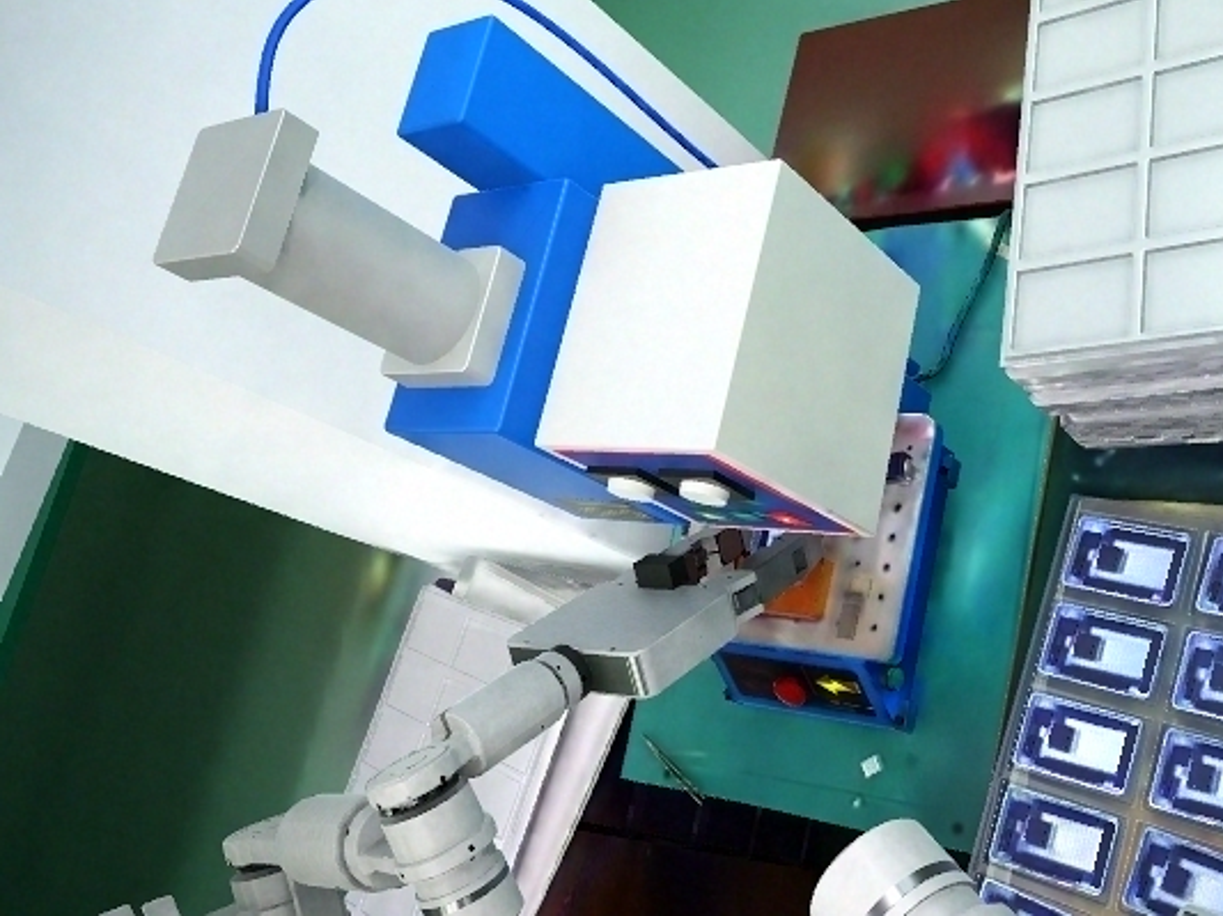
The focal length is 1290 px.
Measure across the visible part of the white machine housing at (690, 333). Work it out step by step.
Actual size ≈ 25.1 cm
Opposite edges: (569, 311), (903, 372)
Size in pixels = √((903 − 569)² + (372 − 311)²) = 340 px
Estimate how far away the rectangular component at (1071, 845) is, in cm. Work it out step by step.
Actual size ≈ 10.3 cm
Opposite edges: (998, 822), (1112, 858)
Size in pixels = √((1112 − 998)² + (858 − 822)²) = 120 px
Distance from the camera = focal length × actual size / size in pixels = 1290 × 10.3 / 120 = 110.7 cm
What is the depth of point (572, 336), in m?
0.909
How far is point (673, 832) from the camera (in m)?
1.810
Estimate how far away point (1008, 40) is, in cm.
153.6
